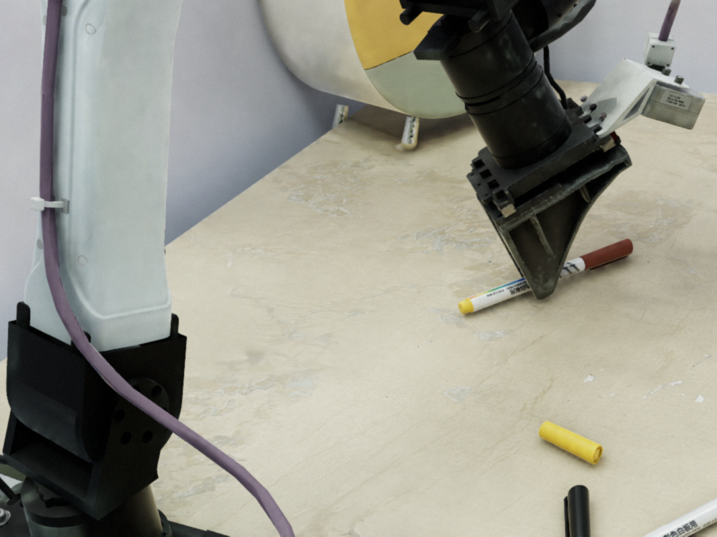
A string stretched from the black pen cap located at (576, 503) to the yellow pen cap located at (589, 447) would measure 0.050 m.
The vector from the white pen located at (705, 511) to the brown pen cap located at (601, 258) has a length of 0.281 m.
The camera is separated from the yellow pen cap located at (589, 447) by 0.700 m.
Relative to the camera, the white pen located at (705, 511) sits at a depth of 0.643 m.
